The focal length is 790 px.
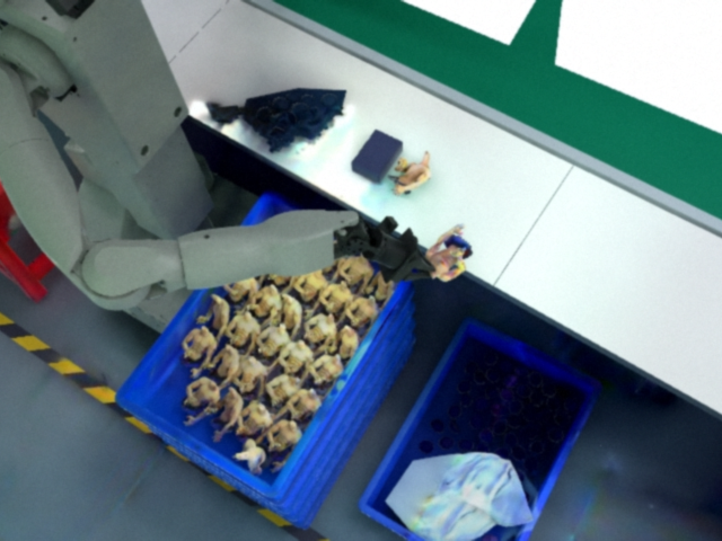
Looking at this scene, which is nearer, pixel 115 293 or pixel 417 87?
pixel 115 293

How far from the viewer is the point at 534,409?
2325 millimetres

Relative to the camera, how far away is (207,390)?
6.223ft

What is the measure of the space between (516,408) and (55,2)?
5.350 feet

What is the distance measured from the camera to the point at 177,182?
2040 millimetres

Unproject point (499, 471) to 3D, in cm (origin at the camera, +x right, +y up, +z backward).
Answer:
(38.4, -55.9, -219.5)

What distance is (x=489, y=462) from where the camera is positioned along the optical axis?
2218 millimetres

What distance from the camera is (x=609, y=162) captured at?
5.880 feet

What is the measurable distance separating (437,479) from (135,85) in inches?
51.39

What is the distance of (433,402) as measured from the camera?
2.37 meters

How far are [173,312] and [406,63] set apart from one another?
1007 mm

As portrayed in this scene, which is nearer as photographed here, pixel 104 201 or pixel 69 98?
pixel 69 98

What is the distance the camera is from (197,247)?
1399mm

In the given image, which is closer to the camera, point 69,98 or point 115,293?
point 115,293

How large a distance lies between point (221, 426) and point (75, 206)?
0.70m

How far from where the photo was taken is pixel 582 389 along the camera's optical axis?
2332 millimetres

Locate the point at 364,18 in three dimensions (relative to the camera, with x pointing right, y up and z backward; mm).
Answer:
(10, 646, -2029)
